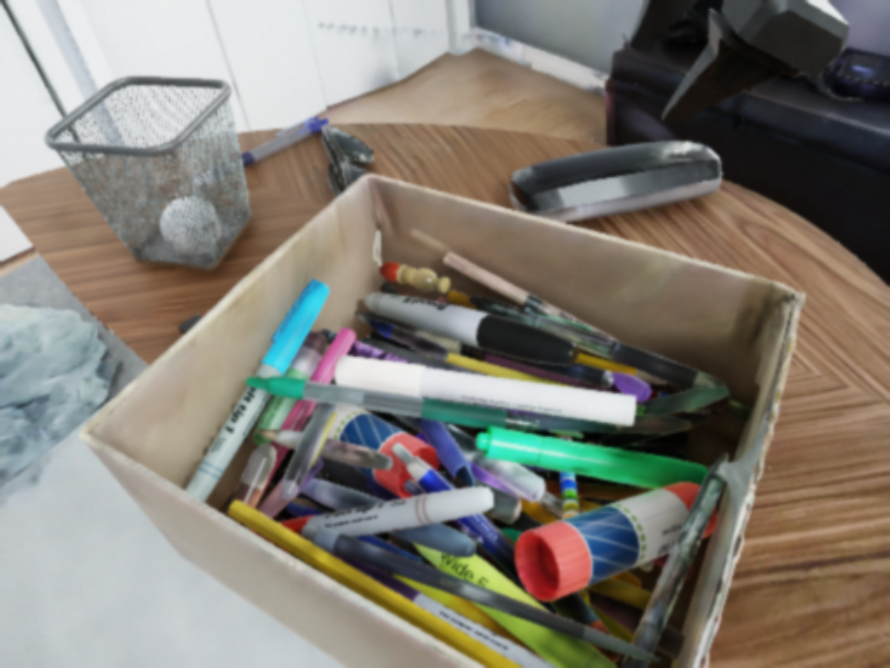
breadth of the mesh pen cup near (228, 220) (cm): 11.4
3D distance between the mesh pen cup near (228, 220) and the green marker near (640, 467) (cm): 34.6
